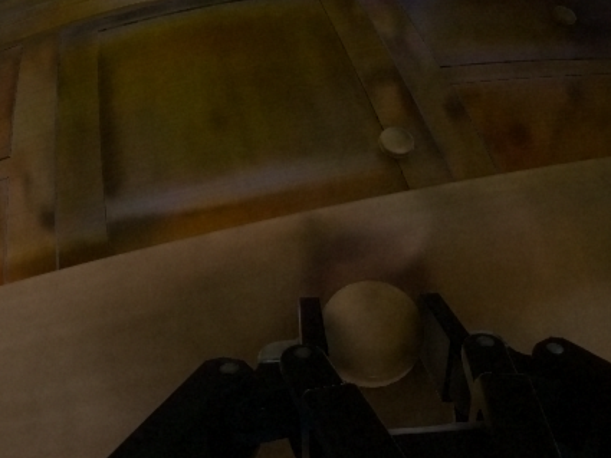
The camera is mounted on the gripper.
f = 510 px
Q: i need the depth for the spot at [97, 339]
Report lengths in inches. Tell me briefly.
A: The distance from the camera to the spot at [97, 339] is 7.2 inches.
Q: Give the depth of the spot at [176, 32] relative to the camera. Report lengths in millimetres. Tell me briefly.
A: Seen from the camera, the spot at [176, 32] lies at a depth of 620 millimetres.
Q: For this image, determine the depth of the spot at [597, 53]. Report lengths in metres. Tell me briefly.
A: The spot at [597, 53] has a depth from the camera of 0.640 metres.
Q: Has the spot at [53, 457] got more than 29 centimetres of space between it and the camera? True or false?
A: False
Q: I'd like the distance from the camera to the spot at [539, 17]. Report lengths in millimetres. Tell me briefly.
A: The spot at [539, 17] is at a depth of 667 millimetres.
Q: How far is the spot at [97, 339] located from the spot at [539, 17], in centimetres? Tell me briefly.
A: Measured in 3D, the distance from the spot at [97, 339] to the spot at [539, 17] is 73.9 centimetres.
